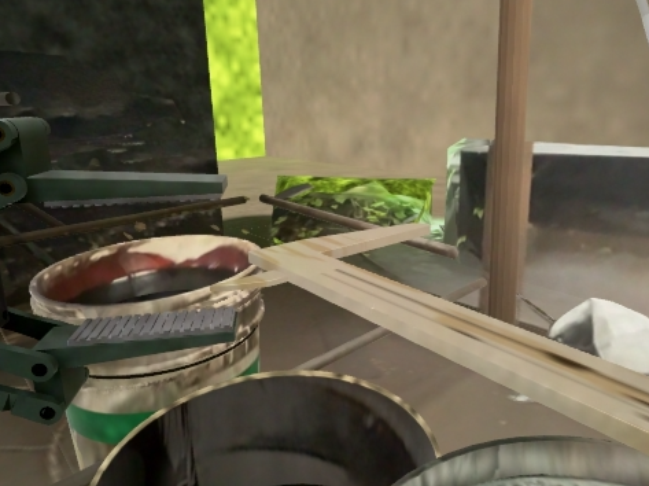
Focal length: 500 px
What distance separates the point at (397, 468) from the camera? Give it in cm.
55 cm
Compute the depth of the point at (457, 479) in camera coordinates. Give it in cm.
28 cm
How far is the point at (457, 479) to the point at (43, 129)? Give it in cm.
27 cm
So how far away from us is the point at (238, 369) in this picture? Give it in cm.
69 cm
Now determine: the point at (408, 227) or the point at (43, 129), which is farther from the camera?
The point at (408, 227)
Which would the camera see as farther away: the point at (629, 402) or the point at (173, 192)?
The point at (173, 192)
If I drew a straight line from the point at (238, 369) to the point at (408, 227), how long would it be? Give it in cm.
50 cm
